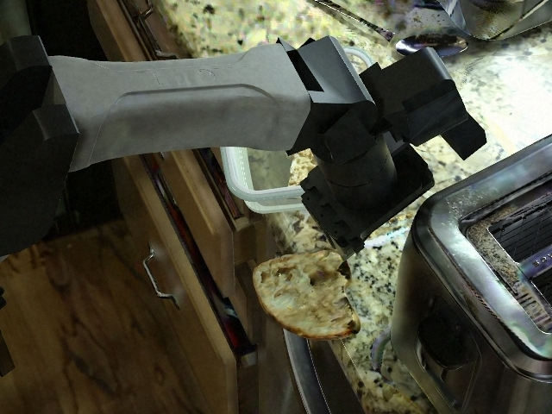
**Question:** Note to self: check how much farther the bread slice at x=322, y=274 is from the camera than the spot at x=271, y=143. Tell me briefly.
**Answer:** 26.3 centimeters.

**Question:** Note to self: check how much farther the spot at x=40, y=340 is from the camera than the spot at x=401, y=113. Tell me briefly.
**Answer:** 121.5 centimeters.

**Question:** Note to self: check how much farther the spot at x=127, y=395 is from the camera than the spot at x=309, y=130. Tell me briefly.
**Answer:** 120.2 centimeters.

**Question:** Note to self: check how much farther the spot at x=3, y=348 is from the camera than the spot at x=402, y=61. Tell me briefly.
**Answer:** 40.9 centimeters.

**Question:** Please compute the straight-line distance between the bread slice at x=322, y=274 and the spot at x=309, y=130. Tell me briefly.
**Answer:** Around 28.3 centimeters.

